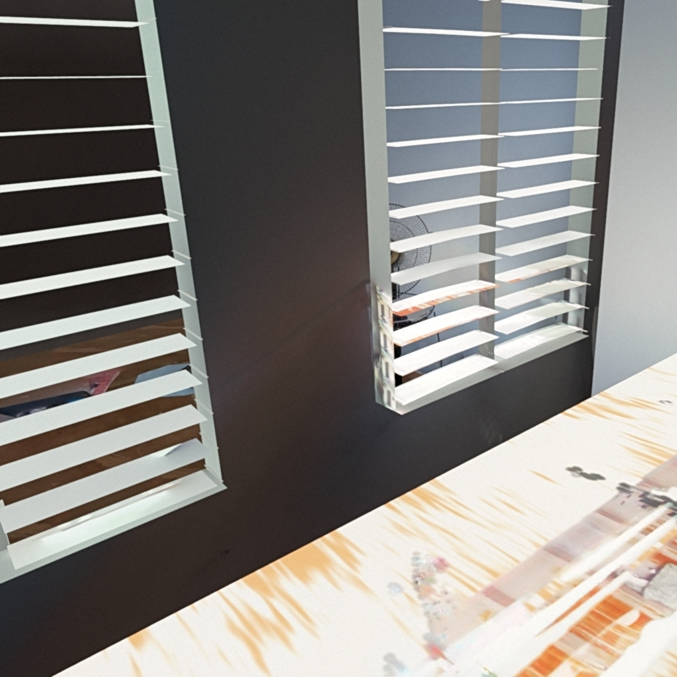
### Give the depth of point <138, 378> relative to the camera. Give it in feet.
around 6.7 ft

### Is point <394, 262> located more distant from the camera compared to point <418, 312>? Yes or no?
yes

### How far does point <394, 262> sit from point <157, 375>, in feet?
around 4.0 ft

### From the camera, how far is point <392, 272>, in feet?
around 9.2 ft

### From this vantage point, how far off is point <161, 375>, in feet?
around 6.7 ft

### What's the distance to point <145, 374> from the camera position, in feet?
around 6.8 ft

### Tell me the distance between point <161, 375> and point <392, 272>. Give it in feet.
around 4.0 ft

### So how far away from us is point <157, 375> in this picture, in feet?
around 6.8 ft

